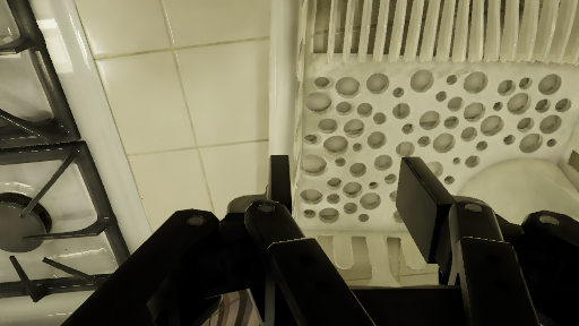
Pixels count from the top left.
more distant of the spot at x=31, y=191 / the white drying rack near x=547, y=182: the spot at x=31, y=191
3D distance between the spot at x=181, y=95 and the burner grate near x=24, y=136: 18.4 centimeters
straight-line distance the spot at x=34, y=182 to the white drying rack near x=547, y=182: 58.9 centimeters
